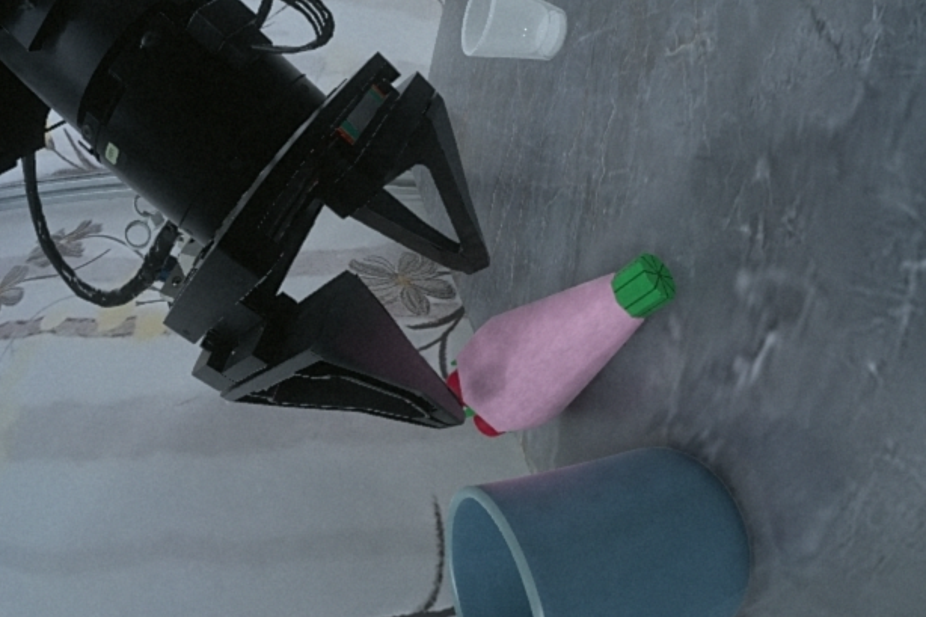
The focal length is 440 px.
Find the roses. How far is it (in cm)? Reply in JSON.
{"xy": [527, 344], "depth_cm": 16.3}
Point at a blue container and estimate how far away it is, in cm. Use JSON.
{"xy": [628, 525], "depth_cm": 9.7}
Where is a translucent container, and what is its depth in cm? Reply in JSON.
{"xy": [496, 20], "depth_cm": 17.0}
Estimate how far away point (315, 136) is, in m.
0.098
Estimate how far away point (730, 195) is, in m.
0.115
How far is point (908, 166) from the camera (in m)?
0.062
